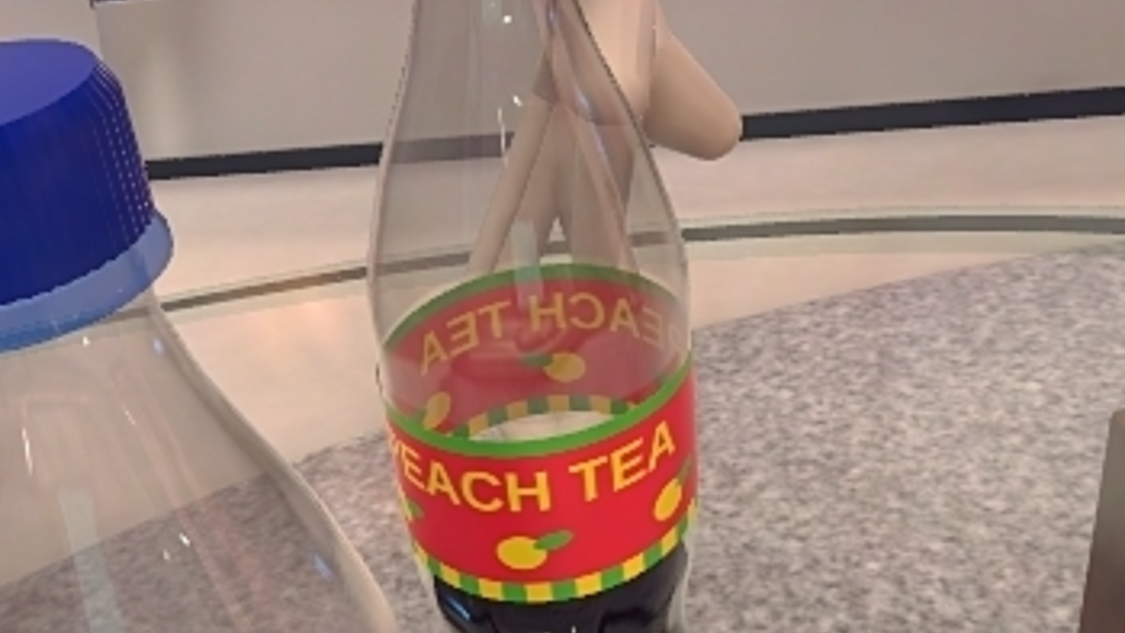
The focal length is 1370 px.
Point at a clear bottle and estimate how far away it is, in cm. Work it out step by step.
Position in the image: (506, 371)
Edge pixels: (379, 396), (693, 357)
Size in pixels = √((693 − 379)² + (396 − 357)²) = 316 px
True size ≈ 6.0 cm
Depth = focal length × true size / size in pixels = 1370 × 6.0 / 316 = 26.0 cm
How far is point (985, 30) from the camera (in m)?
1.407
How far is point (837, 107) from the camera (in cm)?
148.8
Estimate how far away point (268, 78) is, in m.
1.577
